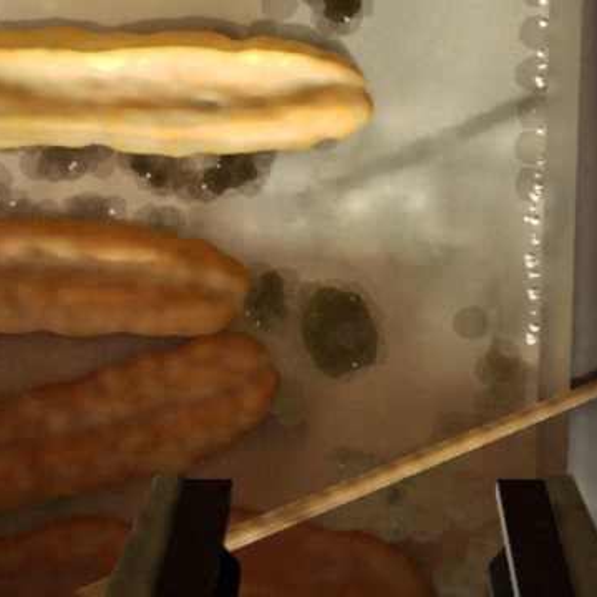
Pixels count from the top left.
Say how far the tool tip is from the dough strip @ [7, 287]. Report lengths in centimeters. Format: JSON
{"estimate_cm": 43.7}
The long wooden stick within 10 centimetres of the fingers' ends? Format: JSON
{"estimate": false}
is the point at [594, 488] more right than the gripper fingers
Format: JSON
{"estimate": true}
how far ahead along the gripper direction is the point at [594, 488]
Report lengths in centimeters. Format: JSON
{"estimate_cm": 17.2}
